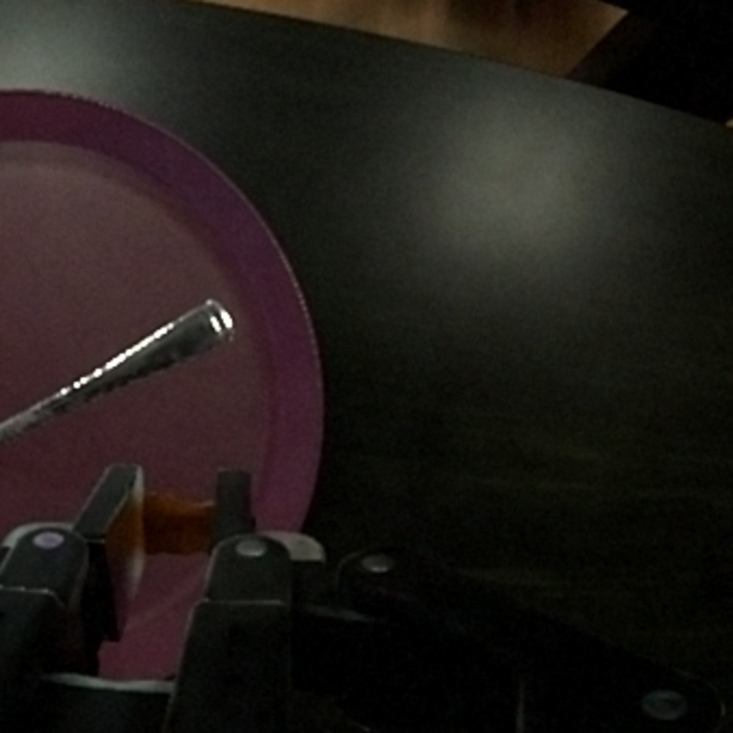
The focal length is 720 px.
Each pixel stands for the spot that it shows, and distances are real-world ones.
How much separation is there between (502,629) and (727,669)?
0.223 metres

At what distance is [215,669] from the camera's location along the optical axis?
0.071 m

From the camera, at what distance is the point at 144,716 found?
0.229 feet

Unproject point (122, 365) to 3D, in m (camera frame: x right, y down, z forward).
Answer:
(-0.071, 0.001, 0.203)

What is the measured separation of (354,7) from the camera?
3.194 feet

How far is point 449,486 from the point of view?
22.7 cm

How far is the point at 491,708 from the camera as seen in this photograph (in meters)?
0.091

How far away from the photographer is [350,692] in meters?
0.103

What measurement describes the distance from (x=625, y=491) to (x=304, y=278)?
0.132 m

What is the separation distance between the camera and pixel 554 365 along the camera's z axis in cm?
23.4

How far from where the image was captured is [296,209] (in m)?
0.220

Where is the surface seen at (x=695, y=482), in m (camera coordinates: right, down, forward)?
(0.119, 0.046, 0.244)

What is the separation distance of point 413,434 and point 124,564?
0.388ft

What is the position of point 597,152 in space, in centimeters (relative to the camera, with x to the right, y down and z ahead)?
(8.4, -7.2, 24.0)

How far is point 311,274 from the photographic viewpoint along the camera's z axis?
221 mm
